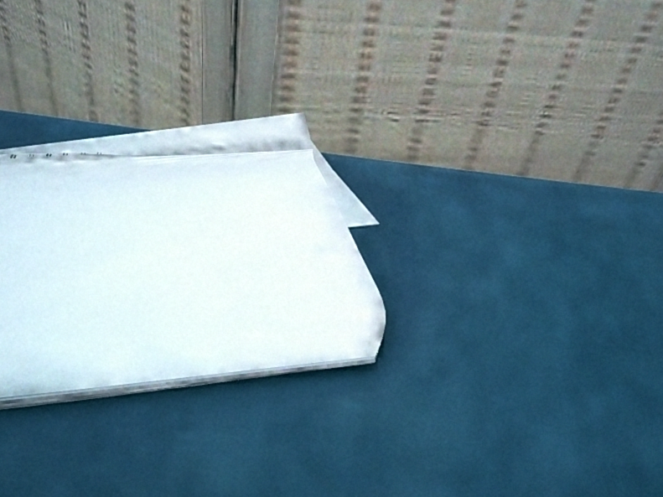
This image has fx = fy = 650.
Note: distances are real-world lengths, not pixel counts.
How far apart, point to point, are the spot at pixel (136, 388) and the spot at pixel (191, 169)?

4.7 inches

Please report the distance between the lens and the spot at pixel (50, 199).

12.4 inches

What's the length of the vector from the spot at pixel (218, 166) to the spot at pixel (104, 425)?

5.6 inches

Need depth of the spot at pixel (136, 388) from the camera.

10.4 inches

